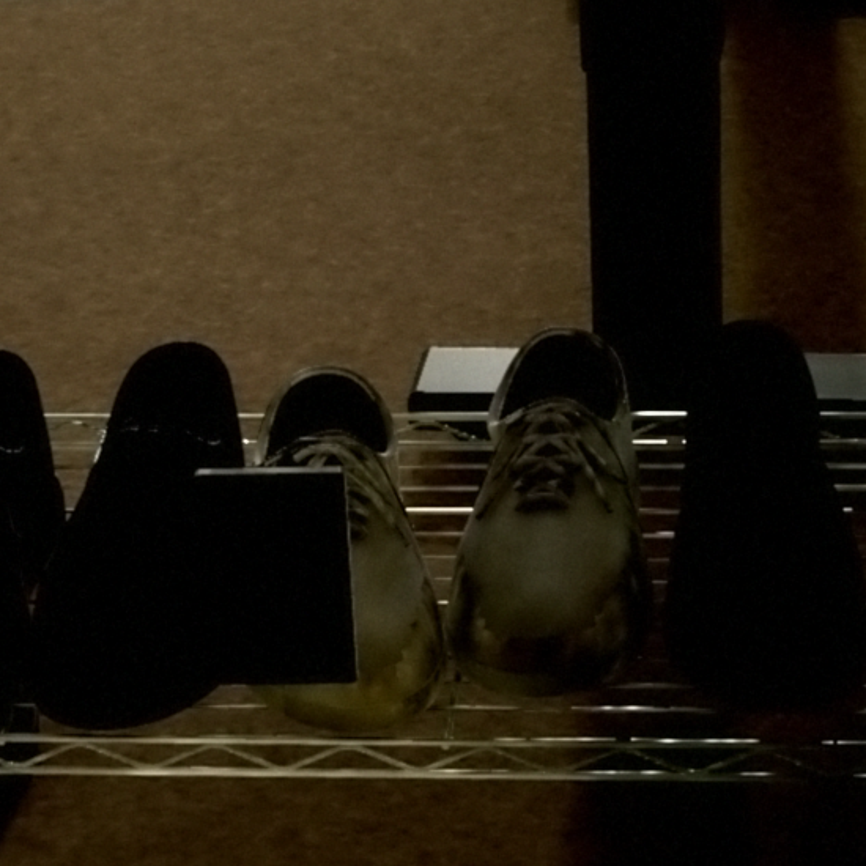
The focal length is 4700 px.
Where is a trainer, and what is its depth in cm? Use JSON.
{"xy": [517, 635], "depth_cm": 246.4}
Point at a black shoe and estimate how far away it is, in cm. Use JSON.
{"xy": [758, 470], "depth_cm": 249.2}
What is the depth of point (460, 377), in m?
3.09
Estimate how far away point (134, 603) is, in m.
2.47
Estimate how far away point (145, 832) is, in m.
2.69
